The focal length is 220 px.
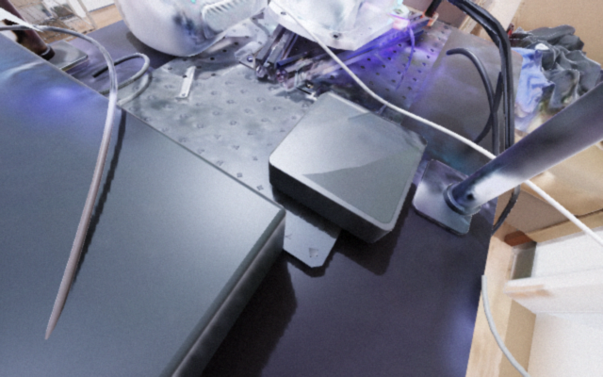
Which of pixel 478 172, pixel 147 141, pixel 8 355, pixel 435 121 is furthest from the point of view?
pixel 435 121

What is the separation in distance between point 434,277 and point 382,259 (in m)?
0.050

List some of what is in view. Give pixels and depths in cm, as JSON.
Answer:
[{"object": "small computer", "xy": [317, 162], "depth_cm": 19.4}]

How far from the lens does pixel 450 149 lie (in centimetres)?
29.0

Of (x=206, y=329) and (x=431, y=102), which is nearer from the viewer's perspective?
(x=206, y=329)

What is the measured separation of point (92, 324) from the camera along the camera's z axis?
3.69 inches

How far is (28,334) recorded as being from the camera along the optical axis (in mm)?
90

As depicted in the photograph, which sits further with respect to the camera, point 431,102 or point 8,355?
point 431,102

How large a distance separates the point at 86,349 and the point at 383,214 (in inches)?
7.13

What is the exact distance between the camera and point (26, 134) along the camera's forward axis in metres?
0.134

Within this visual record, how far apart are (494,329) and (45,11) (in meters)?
2.626

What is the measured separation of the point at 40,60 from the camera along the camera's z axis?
0.165 m

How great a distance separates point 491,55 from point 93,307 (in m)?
0.631

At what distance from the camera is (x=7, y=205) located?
113 millimetres

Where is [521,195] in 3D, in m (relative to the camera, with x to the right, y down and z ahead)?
(0.841, 0.027, 0.850)

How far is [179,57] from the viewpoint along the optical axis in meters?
0.305

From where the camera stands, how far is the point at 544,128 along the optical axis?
6.21 inches

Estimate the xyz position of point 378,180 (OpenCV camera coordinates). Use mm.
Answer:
(66, -7, 192)
